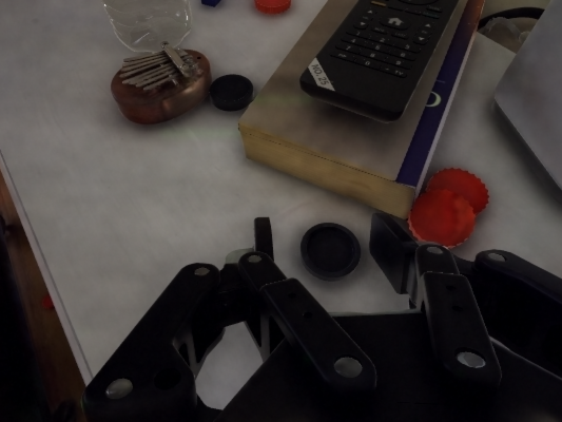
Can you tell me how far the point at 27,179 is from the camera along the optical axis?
0.696 feet

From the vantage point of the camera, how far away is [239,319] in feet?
0.400

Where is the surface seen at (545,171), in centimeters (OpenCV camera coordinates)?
(15.5, -2.3, 21.3)

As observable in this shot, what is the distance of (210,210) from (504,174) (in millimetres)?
180

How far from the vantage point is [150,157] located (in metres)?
0.223

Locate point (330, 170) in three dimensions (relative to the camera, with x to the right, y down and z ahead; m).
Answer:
(0.027, -0.023, 0.196)

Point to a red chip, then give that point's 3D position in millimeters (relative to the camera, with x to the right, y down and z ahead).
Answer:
[438,224], at (84, 7, 191)

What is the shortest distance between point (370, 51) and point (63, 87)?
0.730 ft

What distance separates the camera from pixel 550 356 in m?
0.108

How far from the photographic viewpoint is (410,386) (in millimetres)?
77

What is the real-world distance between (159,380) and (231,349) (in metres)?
0.092

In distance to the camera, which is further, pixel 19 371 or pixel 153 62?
pixel 19 371

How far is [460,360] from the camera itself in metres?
0.075

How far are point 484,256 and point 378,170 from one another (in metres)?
0.074

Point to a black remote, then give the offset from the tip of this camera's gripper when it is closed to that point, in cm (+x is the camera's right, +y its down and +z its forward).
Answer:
(365, 74), offset (2.5, -8.3, 1.1)

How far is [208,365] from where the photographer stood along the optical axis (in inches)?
6.35

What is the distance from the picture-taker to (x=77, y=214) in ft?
0.657

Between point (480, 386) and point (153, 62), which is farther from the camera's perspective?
point (153, 62)
